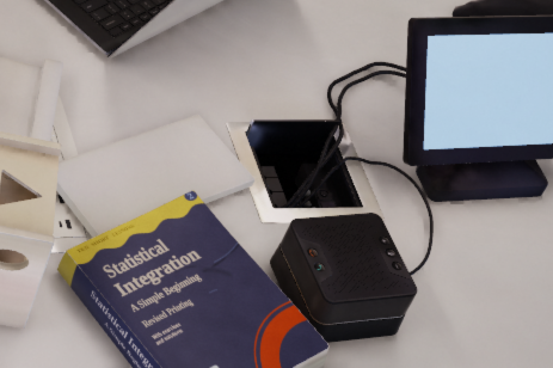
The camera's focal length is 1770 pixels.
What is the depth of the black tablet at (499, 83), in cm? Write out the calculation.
Actual span ≈ 22.7 cm
Endpoints: (499, 15), (499, 198)
Span in pixels = 198 - 15 = 183 px
Distance = focal length × actual span / span in pixels = 1770 × 22.7 / 183 = 219.6 cm
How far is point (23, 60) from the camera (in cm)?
215.4
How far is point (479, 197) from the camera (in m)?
2.160
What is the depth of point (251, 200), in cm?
207.1
